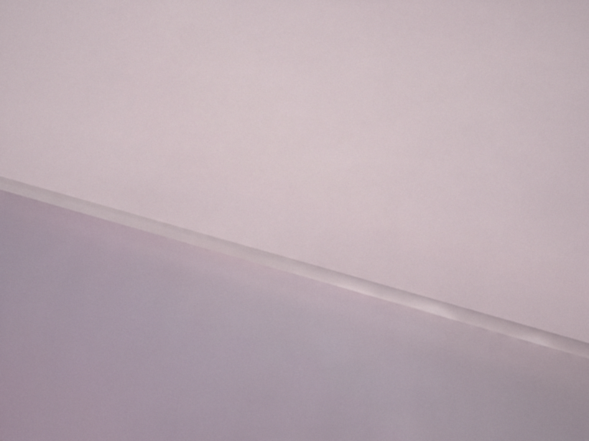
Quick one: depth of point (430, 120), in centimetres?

33.1 cm

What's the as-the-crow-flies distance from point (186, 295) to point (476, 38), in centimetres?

19.7 cm

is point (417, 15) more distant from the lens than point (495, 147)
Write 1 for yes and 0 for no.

1

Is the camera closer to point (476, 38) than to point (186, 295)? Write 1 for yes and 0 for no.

0

